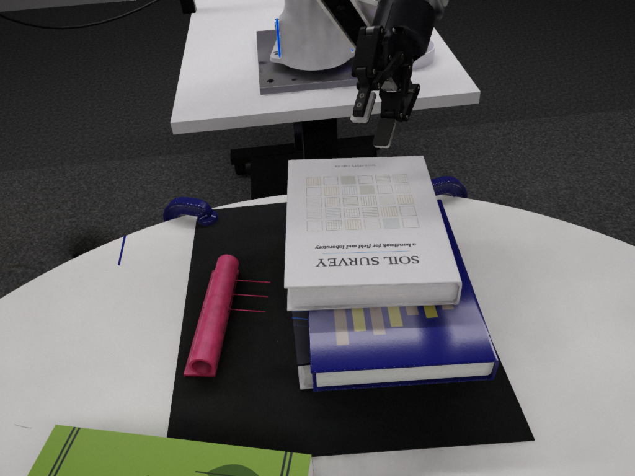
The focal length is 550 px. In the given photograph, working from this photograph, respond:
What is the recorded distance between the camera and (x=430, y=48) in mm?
1191

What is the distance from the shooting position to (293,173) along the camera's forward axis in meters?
0.709

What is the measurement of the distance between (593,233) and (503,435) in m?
0.362

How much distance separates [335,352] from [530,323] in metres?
0.267

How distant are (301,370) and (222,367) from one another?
9.1cm

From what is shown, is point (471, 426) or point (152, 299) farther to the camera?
point (152, 299)

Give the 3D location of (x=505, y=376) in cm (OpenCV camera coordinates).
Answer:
(20.6, 15.2, 60.3)

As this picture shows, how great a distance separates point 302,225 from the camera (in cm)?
63.0

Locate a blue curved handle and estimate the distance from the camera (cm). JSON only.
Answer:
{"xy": [201, 205], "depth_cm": 81.7}

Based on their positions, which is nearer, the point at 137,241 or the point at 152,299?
the point at 152,299

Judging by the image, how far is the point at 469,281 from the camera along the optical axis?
0.606 m

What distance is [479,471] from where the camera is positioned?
52.8cm

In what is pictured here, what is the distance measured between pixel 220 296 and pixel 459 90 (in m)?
0.664

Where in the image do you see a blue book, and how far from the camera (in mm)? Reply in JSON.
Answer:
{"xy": [406, 335], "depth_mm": 552}

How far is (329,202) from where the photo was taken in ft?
2.169

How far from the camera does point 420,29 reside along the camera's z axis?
25.70 inches

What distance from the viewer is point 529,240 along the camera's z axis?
769mm

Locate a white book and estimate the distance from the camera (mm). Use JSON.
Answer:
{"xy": [376, 255], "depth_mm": 590}

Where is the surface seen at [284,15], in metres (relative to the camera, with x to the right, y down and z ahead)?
(-0.065, -0.433, 1.066)

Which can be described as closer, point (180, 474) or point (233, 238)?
point (180, 474)
